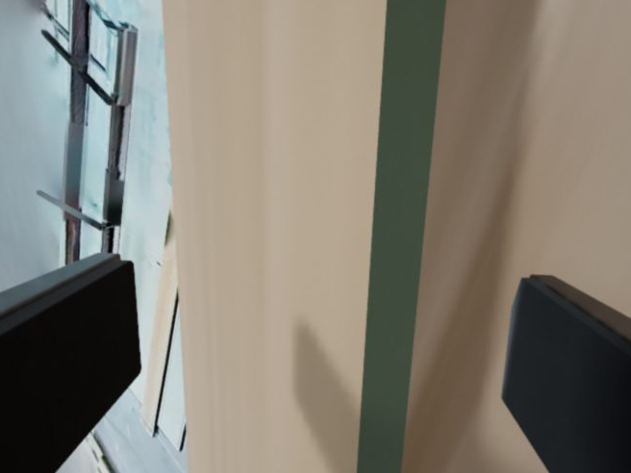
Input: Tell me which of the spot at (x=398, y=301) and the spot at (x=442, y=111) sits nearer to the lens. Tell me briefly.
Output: The spot at (x=398, y=301), it seems.
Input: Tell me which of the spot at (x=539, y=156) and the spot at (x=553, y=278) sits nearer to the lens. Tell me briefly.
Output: The spot at (x=553, y=278), it seems.
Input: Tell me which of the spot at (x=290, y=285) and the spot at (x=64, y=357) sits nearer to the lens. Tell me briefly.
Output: The spot at (x=64, y=357), it seems.
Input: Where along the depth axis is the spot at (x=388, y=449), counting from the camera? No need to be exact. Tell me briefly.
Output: About 10 centimeters.
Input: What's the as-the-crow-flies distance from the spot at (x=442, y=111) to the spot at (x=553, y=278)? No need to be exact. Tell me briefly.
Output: Roughly 8 centimeters.
